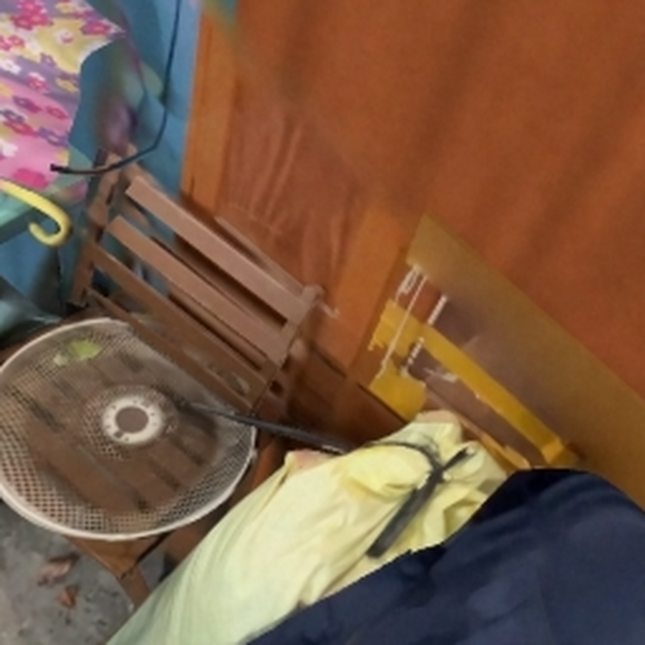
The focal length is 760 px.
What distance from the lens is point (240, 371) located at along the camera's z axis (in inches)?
46.29

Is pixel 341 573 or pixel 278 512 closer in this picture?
pixel 341 573

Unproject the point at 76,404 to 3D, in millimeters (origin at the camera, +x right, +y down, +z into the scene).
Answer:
(-371, 131, 1248)

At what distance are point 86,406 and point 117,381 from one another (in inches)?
2.44

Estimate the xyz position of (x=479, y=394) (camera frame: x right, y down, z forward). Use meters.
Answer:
(0.207, 0.097, 0.964)

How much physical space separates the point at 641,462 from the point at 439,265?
33.2 centimetres

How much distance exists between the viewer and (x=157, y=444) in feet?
4.015

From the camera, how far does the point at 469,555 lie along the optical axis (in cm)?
76.1

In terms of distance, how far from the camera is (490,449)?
1006 mm

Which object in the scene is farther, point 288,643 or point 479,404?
point 479,404

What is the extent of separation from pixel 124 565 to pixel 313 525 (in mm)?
338

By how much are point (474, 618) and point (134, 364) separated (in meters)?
0.789

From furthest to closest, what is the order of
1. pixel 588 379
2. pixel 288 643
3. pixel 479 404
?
pixel 479 404, pixel 288 643, pixel 588 379

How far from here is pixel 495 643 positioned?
25.35 inches

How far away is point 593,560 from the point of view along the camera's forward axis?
692 millimetres

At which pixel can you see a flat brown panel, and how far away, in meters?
(454, 343), 0.948 meters

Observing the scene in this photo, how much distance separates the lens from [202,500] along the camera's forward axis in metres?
1.171

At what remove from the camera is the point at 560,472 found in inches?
30.19
